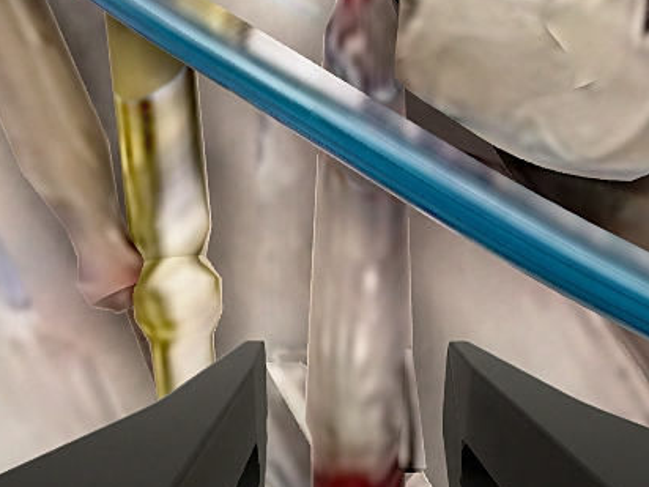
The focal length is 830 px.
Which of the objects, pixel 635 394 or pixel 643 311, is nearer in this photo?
pixel 643 311

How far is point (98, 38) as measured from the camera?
148 mm

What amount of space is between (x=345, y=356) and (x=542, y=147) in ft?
0.15

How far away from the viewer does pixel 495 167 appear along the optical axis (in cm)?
14.7

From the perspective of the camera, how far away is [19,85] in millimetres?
132

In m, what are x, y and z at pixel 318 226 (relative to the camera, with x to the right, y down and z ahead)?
(-0.001, -0.003, 0.131)

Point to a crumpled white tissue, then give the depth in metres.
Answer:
(542, 10), 0.122 metres

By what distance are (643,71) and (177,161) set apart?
75mm

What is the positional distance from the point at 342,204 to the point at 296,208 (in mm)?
19

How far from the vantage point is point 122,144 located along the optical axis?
0.14 m

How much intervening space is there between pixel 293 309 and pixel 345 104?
4.2cm

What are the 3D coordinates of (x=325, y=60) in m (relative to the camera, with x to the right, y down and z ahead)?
(0.000, -0.030, 0.137)

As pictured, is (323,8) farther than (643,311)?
Yes

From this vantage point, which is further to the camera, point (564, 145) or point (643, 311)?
point (564, 145)

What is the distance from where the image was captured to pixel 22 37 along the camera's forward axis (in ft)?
0.44

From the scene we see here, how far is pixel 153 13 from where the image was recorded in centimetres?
12.4

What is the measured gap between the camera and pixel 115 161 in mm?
146

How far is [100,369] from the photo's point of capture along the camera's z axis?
5.65 inches
